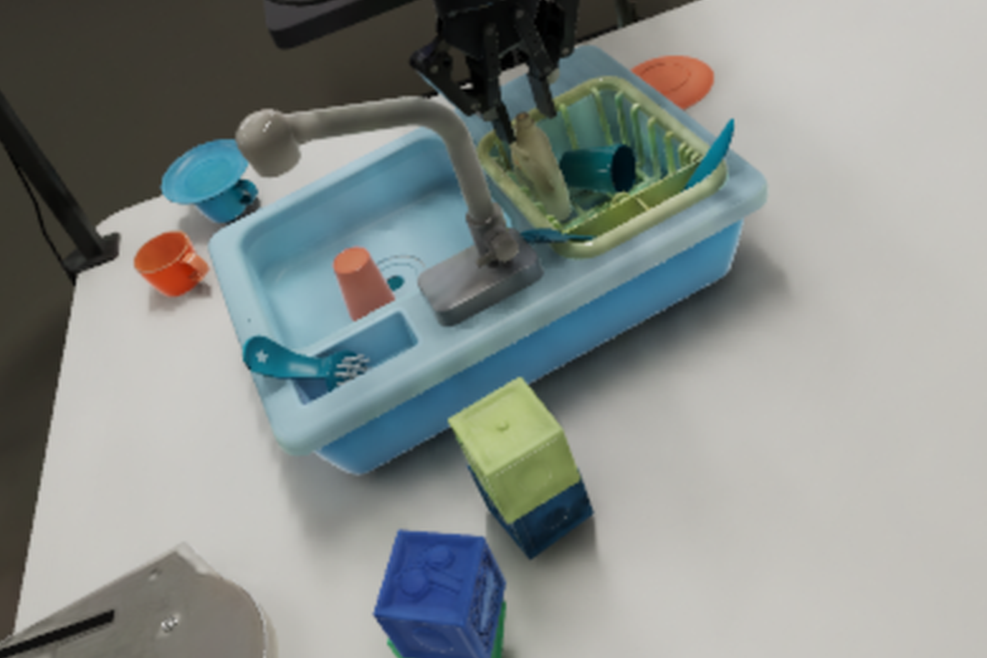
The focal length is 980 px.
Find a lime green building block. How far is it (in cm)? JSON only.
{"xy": [509, 426], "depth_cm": 59.4}
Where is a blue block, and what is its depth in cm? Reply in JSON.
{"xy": [446, 583], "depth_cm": 53.4}
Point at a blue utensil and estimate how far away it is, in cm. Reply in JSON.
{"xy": [282, 365], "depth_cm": 69.4}
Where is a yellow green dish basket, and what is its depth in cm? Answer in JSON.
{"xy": [616, 221], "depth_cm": 71.6}
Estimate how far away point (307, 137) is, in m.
0.572
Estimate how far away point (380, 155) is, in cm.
85.2
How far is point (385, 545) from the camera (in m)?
0.684
